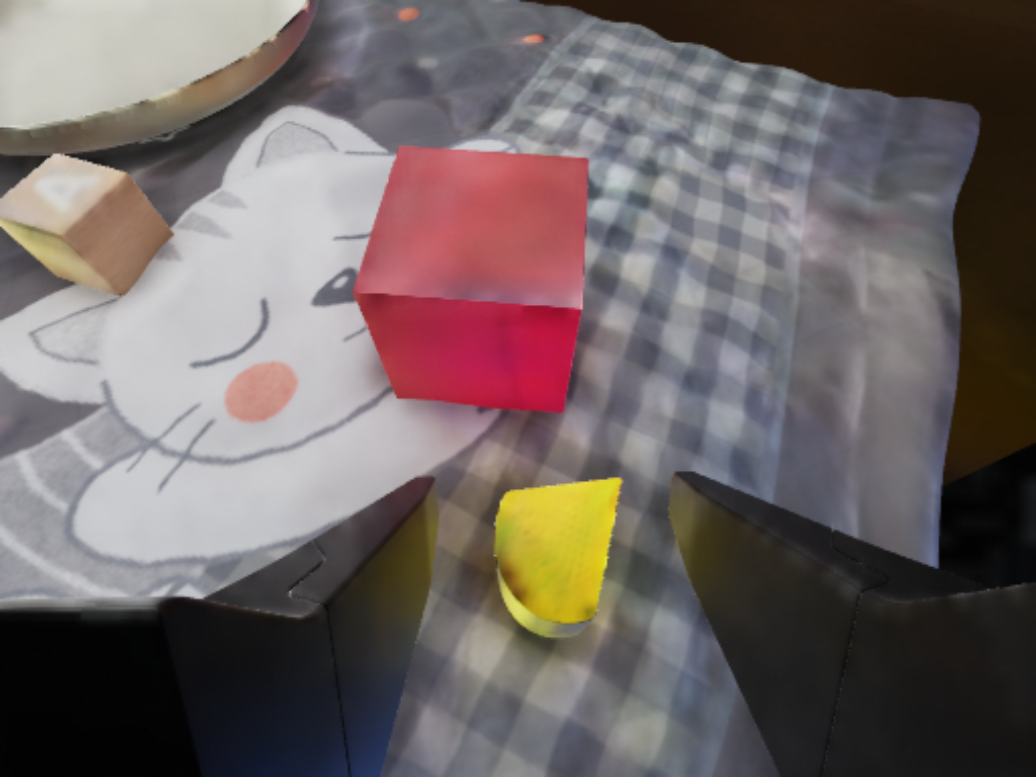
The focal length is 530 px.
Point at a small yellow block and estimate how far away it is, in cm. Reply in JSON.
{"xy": [551, 569], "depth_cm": 10.5}
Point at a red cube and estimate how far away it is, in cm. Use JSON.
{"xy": [476, 233], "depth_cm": 12.3}
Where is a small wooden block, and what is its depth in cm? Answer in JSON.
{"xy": [77, 239], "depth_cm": 15.7}
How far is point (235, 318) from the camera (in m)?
0.17
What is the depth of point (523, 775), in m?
0.11
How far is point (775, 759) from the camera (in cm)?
7.4
